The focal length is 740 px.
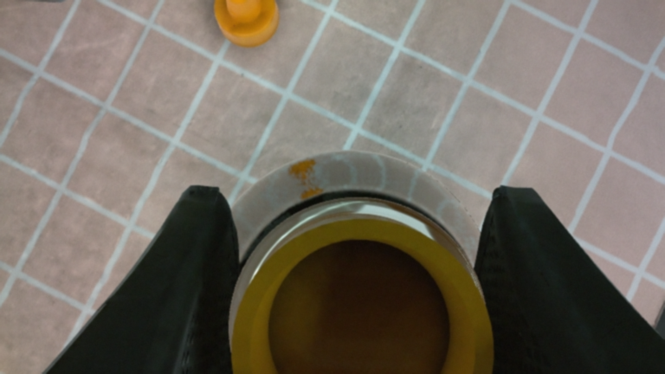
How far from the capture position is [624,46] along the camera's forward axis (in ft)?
1.234

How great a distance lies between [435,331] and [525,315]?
1.5 cm

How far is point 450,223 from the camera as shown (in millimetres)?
110

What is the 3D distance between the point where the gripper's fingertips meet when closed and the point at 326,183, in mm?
15

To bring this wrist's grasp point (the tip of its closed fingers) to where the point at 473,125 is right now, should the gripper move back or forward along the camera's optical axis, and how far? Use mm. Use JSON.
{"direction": "forward", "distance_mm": 275}

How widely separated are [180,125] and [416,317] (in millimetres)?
306

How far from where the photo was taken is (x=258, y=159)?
374mm

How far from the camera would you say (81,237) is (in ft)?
1.222

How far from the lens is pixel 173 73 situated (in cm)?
37.8

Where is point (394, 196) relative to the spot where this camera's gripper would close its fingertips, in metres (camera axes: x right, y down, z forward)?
(0.006, -0.006, 0.004)

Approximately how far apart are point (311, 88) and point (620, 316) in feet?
1.036

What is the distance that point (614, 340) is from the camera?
0.217 feet

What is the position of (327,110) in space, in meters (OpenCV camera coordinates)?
(-0.002, -0.039, 0.376)

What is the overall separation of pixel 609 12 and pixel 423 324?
33.5cm

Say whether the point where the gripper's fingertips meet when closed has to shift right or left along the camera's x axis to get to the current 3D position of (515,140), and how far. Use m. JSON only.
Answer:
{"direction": "right", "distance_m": 0.089}

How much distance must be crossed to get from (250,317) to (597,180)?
33.1 centimetres

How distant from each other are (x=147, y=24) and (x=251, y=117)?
0.071 metres

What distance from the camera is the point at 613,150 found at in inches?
14.67

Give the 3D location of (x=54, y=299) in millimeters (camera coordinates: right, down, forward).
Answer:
(-138, 56, 370)

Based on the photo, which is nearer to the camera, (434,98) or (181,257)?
(181,257)

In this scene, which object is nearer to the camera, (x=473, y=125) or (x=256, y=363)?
(x=256, y=363)

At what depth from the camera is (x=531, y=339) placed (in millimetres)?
73

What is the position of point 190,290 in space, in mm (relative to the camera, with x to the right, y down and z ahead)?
(-14, 10, 75)

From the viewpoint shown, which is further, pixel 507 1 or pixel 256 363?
pixel 507 1

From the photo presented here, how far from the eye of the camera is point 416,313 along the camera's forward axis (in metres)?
0.086
